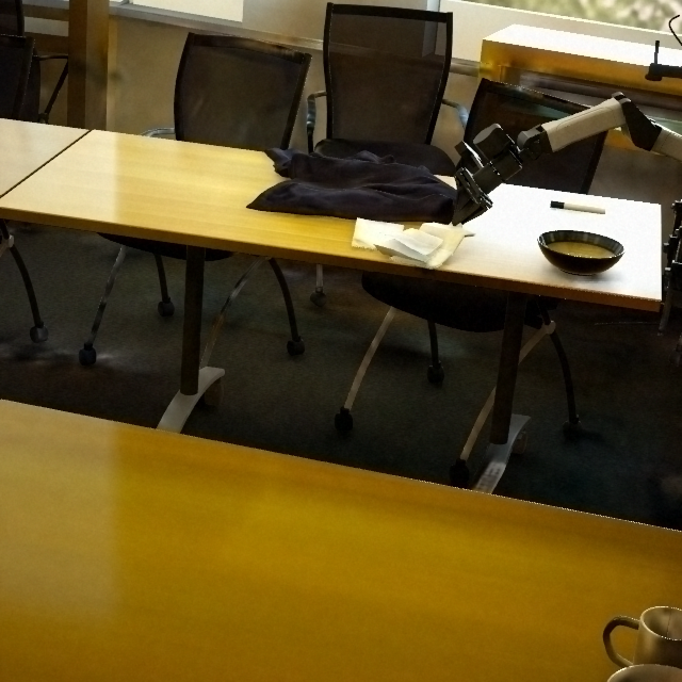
Estimate depth: the white folded paper at x=440, y=229. Use metres.
=> The white folded paper at x=440, y=229 sits 3.6 m from the camera.
In this picture, how far from the camera is the small white paper at x=418, y=241, in metres?
=> From where the picture was taken, the small white paper at x=418, y=241 is about 3.5 m away.
What depth does the camera see pixel x=125, y=474 at, in metres?
=> Pixel x=125, y=474 has a depth from the camera of 2.4 m.
How far apart, point to point, are the white folded paper at x=440, y=229 and pixel x=573, y=573, in metres?
=> The real-world distance between the white folded paper at x=440, y=229 and pixel x=573, y=573 is approximately 1.5 m.
Which is closer: pixel x=677, y=208, pixel x=548, y=524?
=> Between pixel x=677, y=208 and pixel x=548, y=524, the one more in the foreground is pixel x=548, y=524.
How far is the bowl at x=570, y=249 from me, looking through this camera, in metres?
=> The depth at the bowl at x=570, y=249 is 3.6 m.
What distance is the dark blue cloth at x=424, y=193 from the camera at, in metres?
=> Seen from the camera, the dark blue cloth at x=424, y=193 lies at a depth of 3.8 m.
